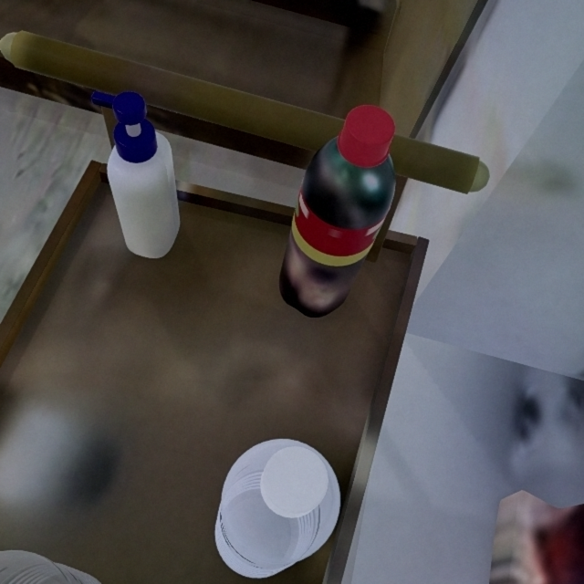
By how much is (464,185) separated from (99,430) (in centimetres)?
33.1

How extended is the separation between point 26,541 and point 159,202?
26.7cm

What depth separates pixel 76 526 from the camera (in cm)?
49.1

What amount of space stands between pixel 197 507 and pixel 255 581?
6.8 cm

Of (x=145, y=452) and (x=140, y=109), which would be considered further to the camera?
(x=145, y=452)

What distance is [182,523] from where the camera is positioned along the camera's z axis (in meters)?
0.502

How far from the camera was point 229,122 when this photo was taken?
0.492 m

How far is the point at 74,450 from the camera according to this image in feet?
1.688

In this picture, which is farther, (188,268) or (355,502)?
(188,268)

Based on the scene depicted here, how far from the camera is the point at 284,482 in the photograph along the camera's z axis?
303 mm

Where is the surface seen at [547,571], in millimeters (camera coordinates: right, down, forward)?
(263, 289, 694)

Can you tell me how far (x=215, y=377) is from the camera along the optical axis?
55.4 cm

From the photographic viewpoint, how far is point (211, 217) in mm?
619

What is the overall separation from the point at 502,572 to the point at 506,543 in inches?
1.20

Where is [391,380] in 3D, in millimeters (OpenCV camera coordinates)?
(82, 73, 554)

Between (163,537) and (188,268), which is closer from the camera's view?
(163,537)

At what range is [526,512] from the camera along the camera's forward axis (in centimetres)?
72.9
